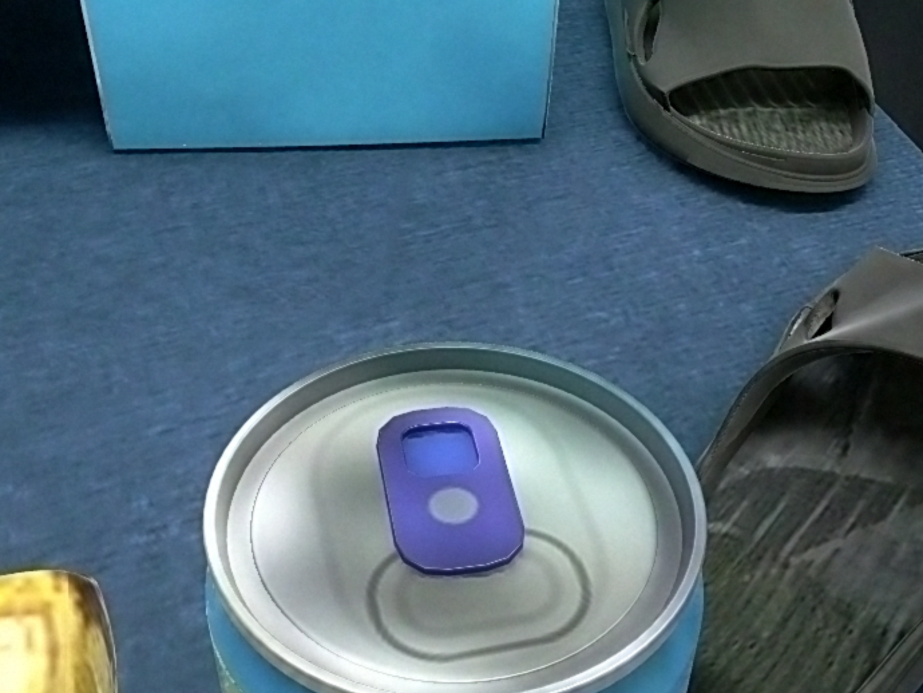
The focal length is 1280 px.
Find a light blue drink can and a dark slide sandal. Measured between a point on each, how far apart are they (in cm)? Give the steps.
Light blue drink can: at (499, 585), depth ≈ 13.2 cm
Dark slide sandal: at (694, 80), depth ≈ 55.7 cm
Difference across the image ≈ 20.1 cm
Depth difference = 55.7 − 13.2 = 42.5 cm
Total distance = √(difference across the image² + depth difference²) = √(20.1² + 42.5²) = 47.0 cm
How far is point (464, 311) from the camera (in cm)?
50.4
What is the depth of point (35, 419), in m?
0.465
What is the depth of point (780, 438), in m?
0.441
